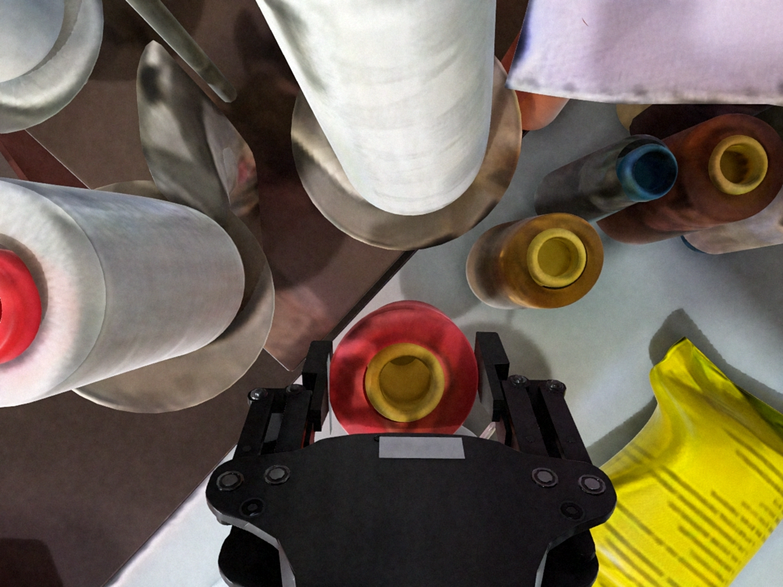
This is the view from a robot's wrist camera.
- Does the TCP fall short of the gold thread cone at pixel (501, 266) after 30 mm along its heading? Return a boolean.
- true
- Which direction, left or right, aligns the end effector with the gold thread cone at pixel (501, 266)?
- right
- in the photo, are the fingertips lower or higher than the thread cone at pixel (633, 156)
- lower
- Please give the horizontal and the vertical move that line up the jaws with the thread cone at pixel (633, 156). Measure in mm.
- 92 mm right, 53 mm up
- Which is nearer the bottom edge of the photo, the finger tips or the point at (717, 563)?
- the point at (717, 563)
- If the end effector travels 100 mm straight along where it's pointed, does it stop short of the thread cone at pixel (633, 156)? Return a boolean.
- false
